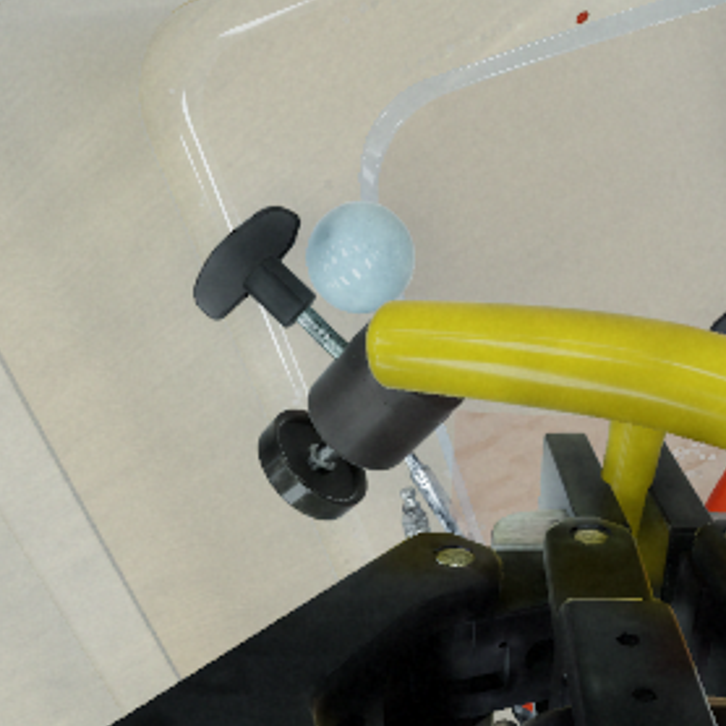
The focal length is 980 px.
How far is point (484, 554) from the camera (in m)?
0.12
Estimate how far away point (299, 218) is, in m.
0.22
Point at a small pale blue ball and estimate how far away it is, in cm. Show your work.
Position in the image: (356, 272)
Opposite edges: (360, 201), (360, 313)
Size in the image = 313 - 201 = 112 px
Real size ≈ 2.4 cm
Distance from the camera = focal length · real size / size in the image = 980 · 2.4 / 112 = 21.0 cm
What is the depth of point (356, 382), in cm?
21.7
